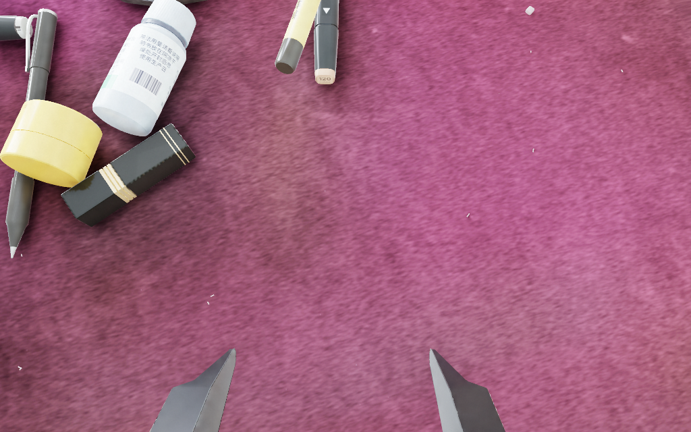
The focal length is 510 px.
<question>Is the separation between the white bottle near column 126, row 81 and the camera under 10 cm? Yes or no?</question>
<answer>No.</answer>
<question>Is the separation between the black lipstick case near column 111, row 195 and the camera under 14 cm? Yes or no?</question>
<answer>No.</answer>
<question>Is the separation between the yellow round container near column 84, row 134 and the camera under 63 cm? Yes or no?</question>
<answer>Yes.</answer>
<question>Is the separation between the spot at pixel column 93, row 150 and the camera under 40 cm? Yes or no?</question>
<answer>Yes.</answer>
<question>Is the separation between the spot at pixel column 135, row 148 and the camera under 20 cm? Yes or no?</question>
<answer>No.</answer>
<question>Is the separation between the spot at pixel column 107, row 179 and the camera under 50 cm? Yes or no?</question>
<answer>Yes.</answer>
